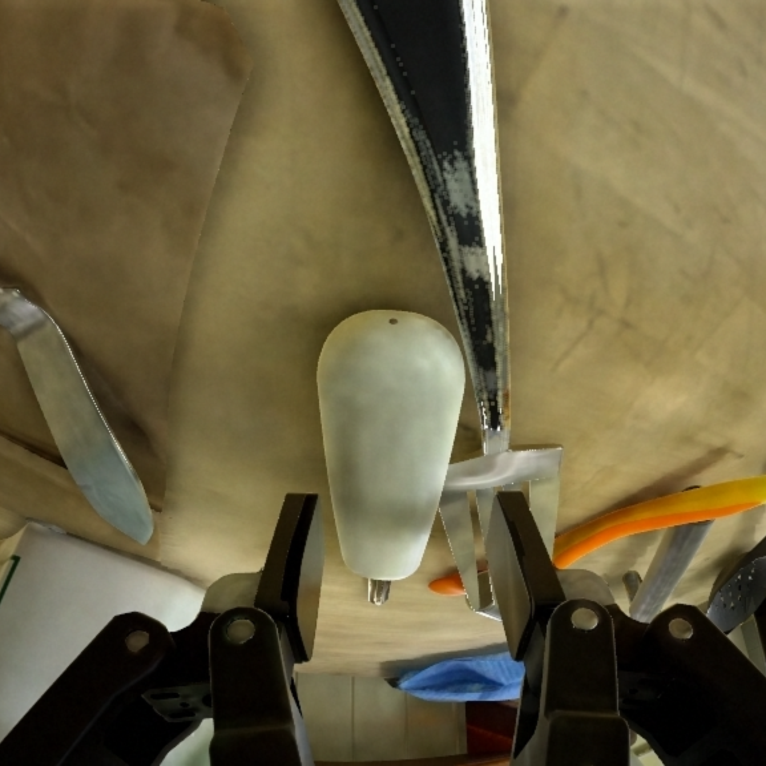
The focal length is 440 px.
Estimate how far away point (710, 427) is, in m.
0.115
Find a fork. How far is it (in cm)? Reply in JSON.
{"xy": [418, 73], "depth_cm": 4.9}
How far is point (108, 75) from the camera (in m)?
0.045
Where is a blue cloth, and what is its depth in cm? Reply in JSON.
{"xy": [502, 678], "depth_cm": 34.2}
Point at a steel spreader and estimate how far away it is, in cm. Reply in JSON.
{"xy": [113, 499], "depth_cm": 10.0}
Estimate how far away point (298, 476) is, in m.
0.125
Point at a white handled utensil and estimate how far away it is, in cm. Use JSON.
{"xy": [387, 394], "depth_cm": 7.6}
